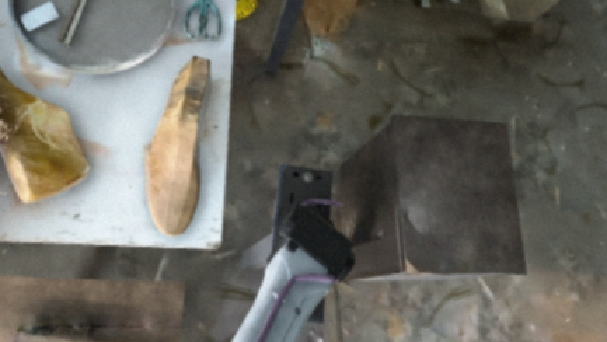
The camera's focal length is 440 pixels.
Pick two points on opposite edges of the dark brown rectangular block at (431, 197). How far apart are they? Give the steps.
True size: about 45.9 cm
Edges: (340, 197), (517, 197)
Size in the image = 517 - 340 = 177 px
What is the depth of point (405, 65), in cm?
155.4
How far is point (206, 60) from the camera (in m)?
0.61
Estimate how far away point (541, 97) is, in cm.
160.1
